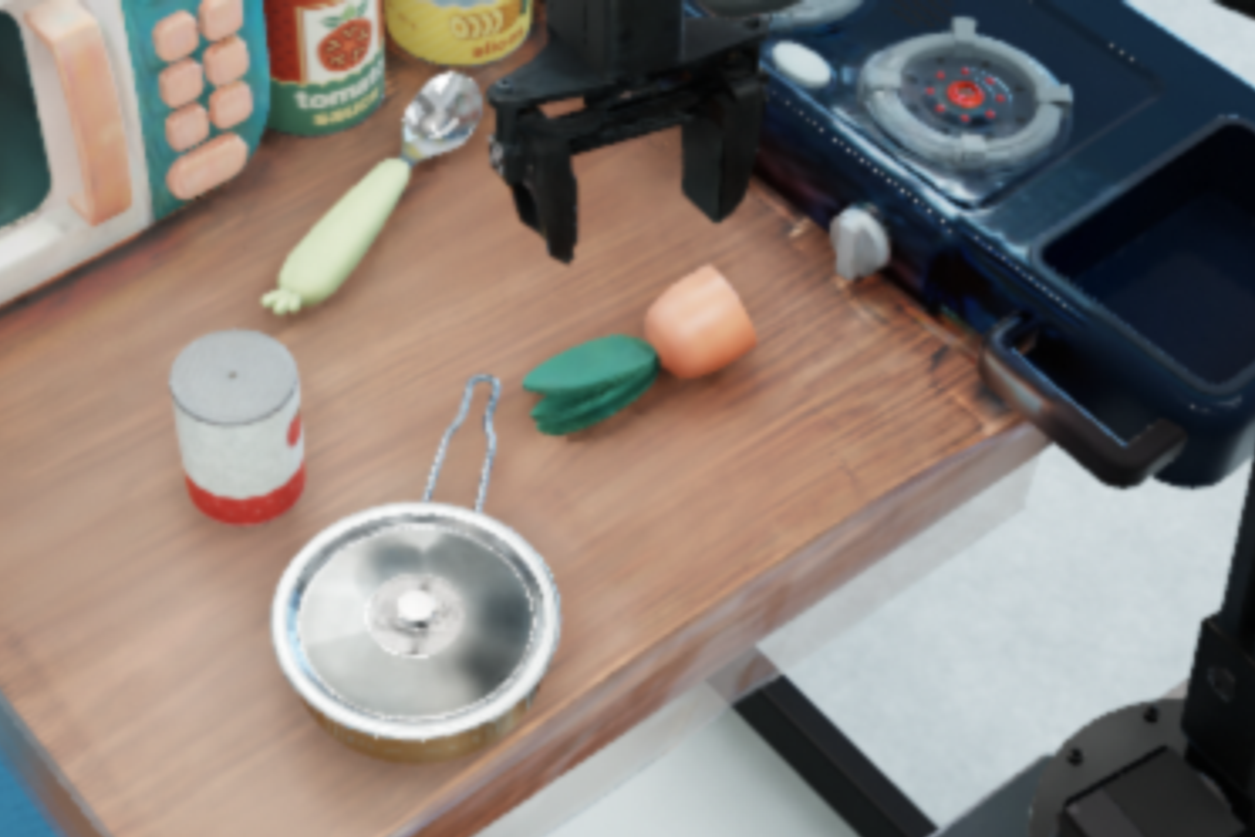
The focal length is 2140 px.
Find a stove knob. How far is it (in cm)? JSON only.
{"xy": [845, 234], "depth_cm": 87.1}
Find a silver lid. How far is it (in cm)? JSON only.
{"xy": [409, 609], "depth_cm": 72.9}
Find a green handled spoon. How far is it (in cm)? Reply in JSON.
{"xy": [322, 268], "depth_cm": 85.4}
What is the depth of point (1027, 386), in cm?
81.6
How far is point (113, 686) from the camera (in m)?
0.746
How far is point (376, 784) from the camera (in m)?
0.728
